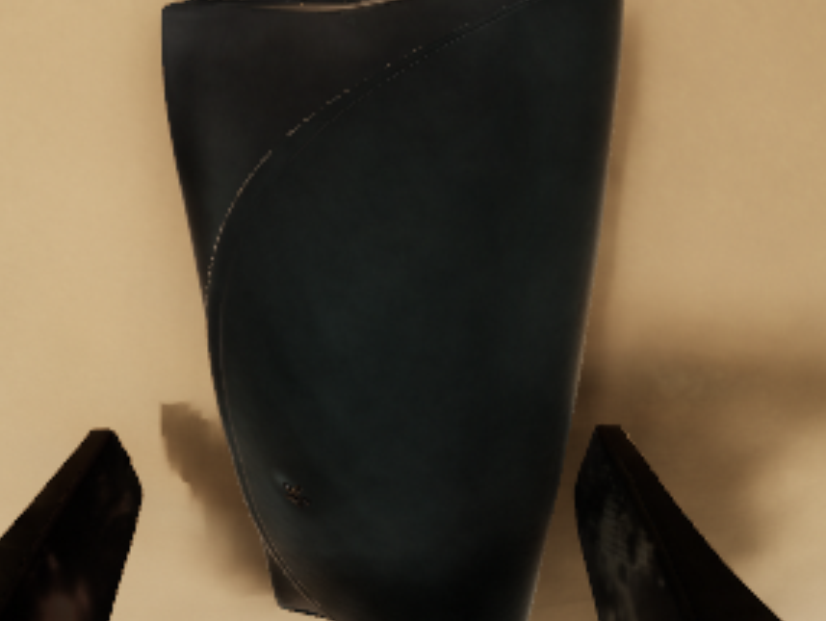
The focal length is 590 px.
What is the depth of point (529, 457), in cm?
9.3
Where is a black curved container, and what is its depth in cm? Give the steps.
Location: (405, 469)
Endpoints: (207, 332), (586, 332)
Size in pixels = 586 - 207 = 379 px
Actual size ~ 5.9 cm
Distance = focal length * actual size / size in pixels = 590 * 5.9 / 379 = 9.2 cm
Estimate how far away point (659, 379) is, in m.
0.13
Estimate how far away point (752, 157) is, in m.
0.10
